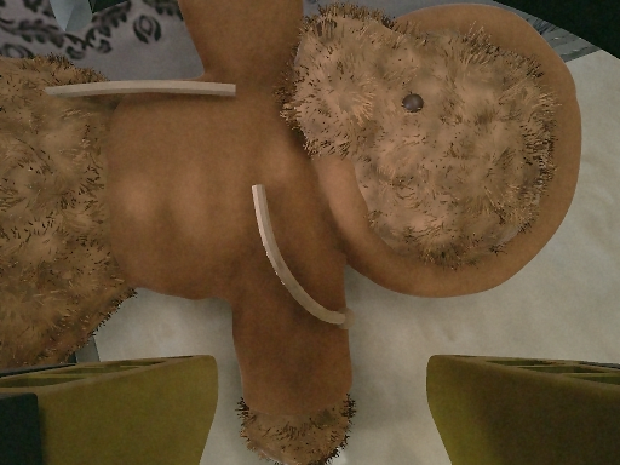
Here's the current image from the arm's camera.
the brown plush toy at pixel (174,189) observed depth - 10.6 cm.
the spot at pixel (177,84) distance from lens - 11.1 cm.
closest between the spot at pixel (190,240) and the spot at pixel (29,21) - The spot at pixel (190,240).
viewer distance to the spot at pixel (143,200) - 10.4 cm.
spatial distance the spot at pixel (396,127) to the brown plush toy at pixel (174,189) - 7.0 cm.
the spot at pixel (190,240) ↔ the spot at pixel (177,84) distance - 5.3 cm.
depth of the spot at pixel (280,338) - 11.2 cm.
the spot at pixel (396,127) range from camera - 9.4 cm.
